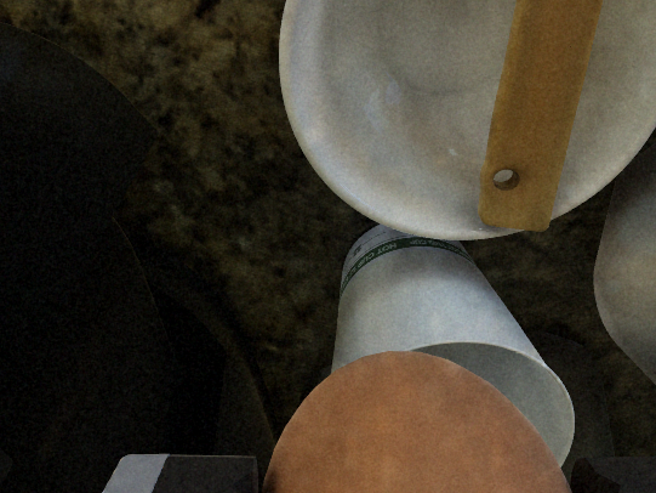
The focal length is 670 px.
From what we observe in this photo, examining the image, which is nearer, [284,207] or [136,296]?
[136,296]

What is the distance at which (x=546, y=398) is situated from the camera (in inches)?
9.64

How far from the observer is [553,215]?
9.27 inches

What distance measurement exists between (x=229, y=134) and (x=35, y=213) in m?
0.14

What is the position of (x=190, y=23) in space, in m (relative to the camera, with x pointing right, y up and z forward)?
(-0.054, 0.088, 0.263)

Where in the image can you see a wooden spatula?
(517, 134)

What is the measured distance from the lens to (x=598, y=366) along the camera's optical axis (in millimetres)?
354

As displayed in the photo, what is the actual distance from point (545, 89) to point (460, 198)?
5.5 centimetres

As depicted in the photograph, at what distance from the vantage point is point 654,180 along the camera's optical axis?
235 mm

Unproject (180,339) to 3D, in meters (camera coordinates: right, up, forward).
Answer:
(-0.063, -0.039, 0.284)

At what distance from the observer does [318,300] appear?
32.9 centimetres

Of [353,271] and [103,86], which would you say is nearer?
[103,86]

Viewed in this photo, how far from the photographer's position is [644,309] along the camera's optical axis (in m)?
0.21

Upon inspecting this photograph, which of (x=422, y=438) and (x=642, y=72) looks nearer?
(x=422, y=438)

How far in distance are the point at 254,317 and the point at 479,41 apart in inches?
6.55

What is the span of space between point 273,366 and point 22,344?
227mm

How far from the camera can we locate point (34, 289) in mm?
138

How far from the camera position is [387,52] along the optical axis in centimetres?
26.2
